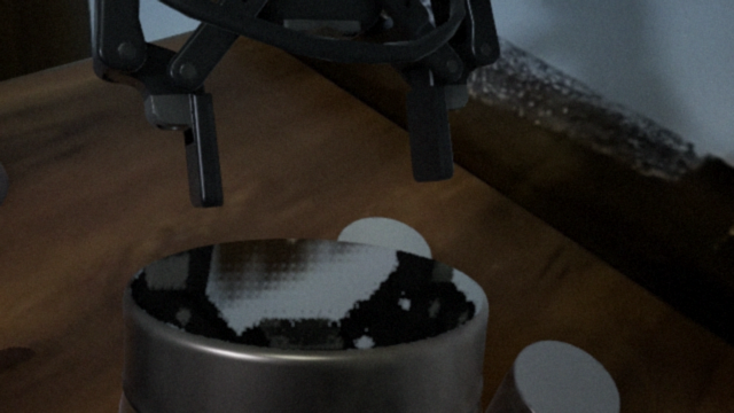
The distance between the camera and point 393,264 comes out to 140 mm.
distance from point 146,285 to point 482,30 is roughly 183 mm
The scene depth at point 482,30 is 252 mm.
